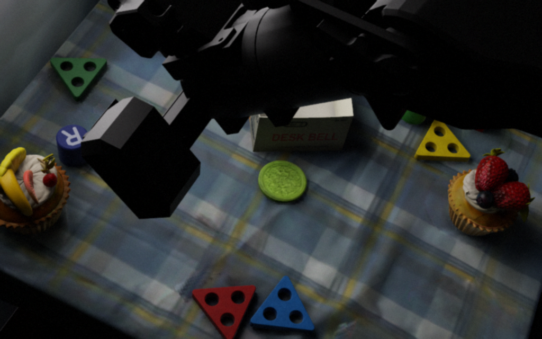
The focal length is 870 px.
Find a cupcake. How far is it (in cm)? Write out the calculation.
Position in the image: (45, 189)
Endpoints: (35, 154), (35, 233)
Size in the image = 233 − 154 = 79 px
Real size ≈ 6.9 cm
Depth = focal length × real size / size in the image = 870 × 6.9 / 79 = 76.0 cm
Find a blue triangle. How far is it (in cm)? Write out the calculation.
Position in the image: (281, 309)
Endpoints: (281, 330), (288, 276)
Size in the image = √((288 − 281)² + (330 − 276)²) = 54 px
Real size ≈ 4.8 cm
Depth = focal length × real size / size in the image = 870 × 4.8 / 54 = 77.3 cm
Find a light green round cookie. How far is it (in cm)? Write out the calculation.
Position in the image: (273, 180)
Endpoints: (258, 181), (306, 181)
Size in the image = 306 − 258 = 48 px
Real size ≈ 4.5 cm
Depth = focal length × real size / size in the image = 870 × 4.5 / 48 = 81.6 cm
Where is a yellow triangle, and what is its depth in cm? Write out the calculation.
Position in the image: (439, 145)
Endpoints: (423, 137), (466, 161)
Size in the image = √((466 − 423)² + (161 − 137)²) = 49 px
Real size ≈ 4.7 cm
Depth = focal length × real size / size in the image = 870 × 4.7 / 49 = 83.4 cm
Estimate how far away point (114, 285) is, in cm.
73.4
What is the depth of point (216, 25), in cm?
47.2
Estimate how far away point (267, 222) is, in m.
0.78
